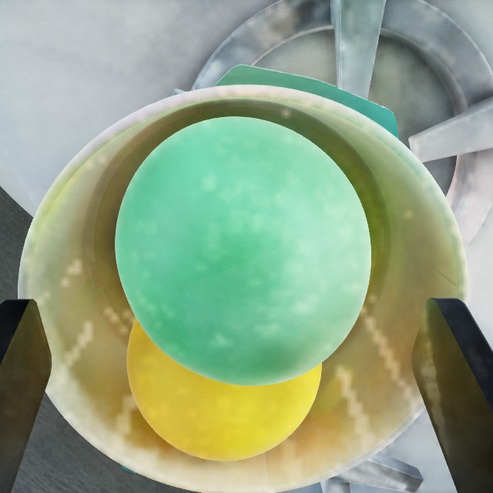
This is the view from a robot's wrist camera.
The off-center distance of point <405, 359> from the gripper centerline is 0.057 meters to the right.
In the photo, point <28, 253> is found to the left of the gripper.
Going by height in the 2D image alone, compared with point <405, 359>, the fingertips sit higher.
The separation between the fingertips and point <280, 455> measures 0.081 meters.
